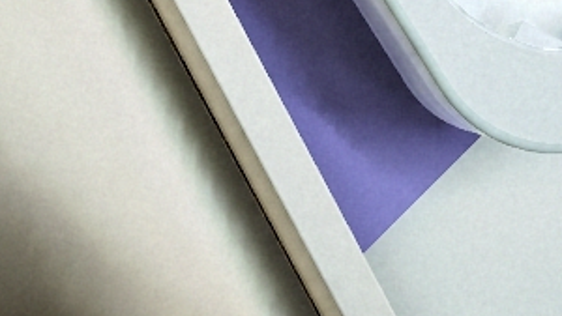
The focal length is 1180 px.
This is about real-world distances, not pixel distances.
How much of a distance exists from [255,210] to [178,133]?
1.6 cm

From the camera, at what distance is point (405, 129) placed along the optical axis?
181mm

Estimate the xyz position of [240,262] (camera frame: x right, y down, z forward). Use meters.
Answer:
(-0.006, 0.016, 0.180)

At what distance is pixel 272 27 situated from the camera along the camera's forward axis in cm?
17.9

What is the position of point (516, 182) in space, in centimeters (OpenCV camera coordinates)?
(3.6, 0.4, 18.3)

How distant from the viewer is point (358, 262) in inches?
6.04

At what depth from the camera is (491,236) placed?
0.602 feet

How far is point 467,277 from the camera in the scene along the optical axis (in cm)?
18.4

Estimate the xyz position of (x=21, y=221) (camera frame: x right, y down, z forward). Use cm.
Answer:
(-3.9, 1.0, 17.8)

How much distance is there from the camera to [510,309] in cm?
18.4

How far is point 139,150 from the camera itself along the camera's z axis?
17.8 centimetres

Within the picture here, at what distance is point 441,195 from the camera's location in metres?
0.183

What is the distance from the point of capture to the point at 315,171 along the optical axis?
0.153 meters

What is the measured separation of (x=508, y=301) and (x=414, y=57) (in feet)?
0.184
